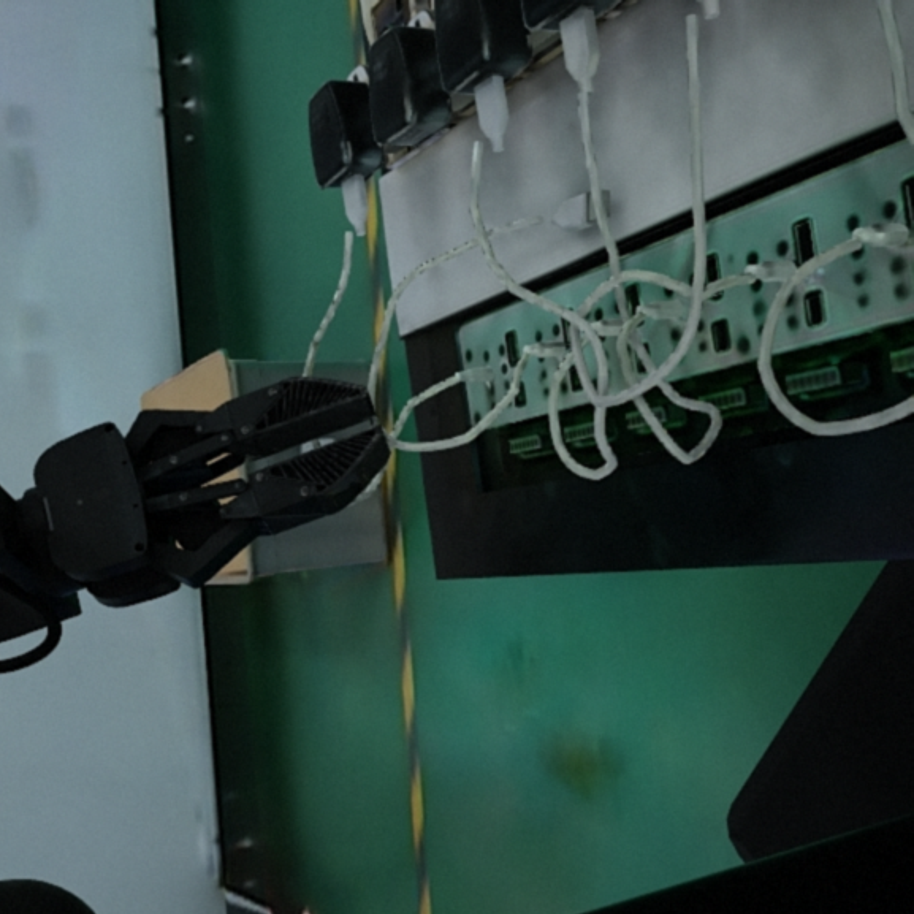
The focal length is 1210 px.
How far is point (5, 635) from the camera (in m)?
0.637
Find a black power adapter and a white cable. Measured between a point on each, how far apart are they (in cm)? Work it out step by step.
Black power adapter: at (330, 137), depth: about 65.1 cm
White cable: at (509, 399), depth: about 56.3 cm
Difference in the image plane: about 17.4 cm
Depth difference = 65.1 - 56.3 = 8.8 cm
Straight-line distance = sqrt(difference in the image plane^2 + depth difference^2) = sqrt(17.4^2 + 8.8^2) = 19.5 cm
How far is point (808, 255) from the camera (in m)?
0.455
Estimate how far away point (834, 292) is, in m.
0.446
